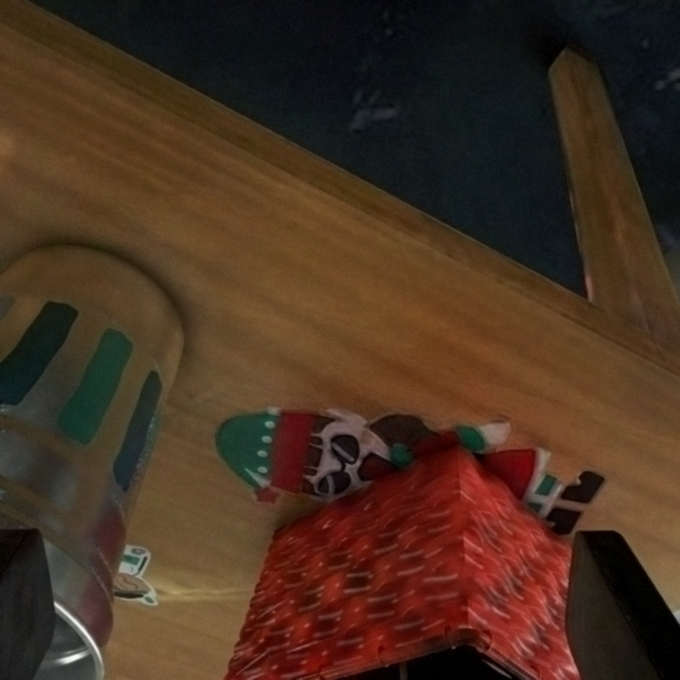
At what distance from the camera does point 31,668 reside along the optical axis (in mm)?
110

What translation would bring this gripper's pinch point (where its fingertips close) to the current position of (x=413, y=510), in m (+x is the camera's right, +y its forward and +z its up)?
(0.034, 0.150, -0.033)

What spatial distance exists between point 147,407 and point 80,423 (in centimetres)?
3.2

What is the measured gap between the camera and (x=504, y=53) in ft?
2.301

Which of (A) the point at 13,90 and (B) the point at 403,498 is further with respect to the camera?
(B) the point at 403,498

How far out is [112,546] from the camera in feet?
0.625

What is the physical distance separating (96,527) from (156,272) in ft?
0.323

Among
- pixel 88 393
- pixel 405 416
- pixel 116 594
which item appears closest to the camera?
pixel 88 393

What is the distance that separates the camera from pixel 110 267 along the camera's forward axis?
240 millimetres

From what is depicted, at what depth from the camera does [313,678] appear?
249 millimetres

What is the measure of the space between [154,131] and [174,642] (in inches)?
13.41

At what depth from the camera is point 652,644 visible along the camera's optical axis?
0.087 m

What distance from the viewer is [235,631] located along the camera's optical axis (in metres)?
0.420

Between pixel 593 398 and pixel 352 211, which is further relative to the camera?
pixel 593 398

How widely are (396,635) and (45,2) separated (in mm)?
728

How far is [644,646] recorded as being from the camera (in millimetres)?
87

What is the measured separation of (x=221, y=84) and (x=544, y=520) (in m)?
0.604

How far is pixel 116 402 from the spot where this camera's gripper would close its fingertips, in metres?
0.102

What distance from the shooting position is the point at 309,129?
776 mm

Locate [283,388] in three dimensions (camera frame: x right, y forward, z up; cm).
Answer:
(-2.2, 28.1, -1.9)

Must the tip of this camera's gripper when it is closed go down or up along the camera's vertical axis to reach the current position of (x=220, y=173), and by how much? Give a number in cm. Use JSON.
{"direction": "up", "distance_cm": 8.7}

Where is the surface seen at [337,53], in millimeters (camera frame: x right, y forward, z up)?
(-2, 719, 293)

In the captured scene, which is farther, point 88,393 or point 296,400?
point 296,400

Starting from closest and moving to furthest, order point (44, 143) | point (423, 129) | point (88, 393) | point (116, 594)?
point (88, 393) → point (44, 143) → point (116, 594) → point (423, 129)

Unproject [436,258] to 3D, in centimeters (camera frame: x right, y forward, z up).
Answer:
(3.2, 23.3, 2.7)

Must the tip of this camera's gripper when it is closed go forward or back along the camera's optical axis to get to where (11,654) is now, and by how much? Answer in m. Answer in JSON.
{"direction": "back", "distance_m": 0.025}

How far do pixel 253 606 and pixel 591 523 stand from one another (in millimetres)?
155
